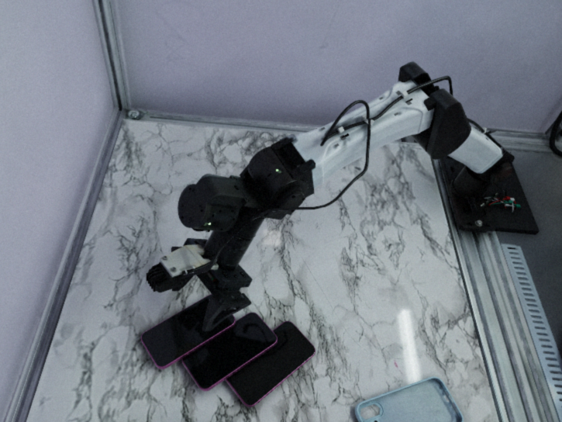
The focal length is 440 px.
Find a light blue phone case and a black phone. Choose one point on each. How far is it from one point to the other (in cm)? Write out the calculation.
Light blue phone case: at (415, 420), depth ≈ 65.8 cm
Black phone: at (211, 371), depth ≈ 67.1 cm
Offset in the image plane ≈ 31.2 cm
Depth offset = 67.1 - 65.8 = 1.3 cm
Straight-line distance = √(offset in the image plane² + depth offset²) = √(31.2² + 1.3²) = 31.2 cm
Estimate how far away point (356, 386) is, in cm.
68.7
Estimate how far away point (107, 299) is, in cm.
75.6
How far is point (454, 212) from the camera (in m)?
0.89
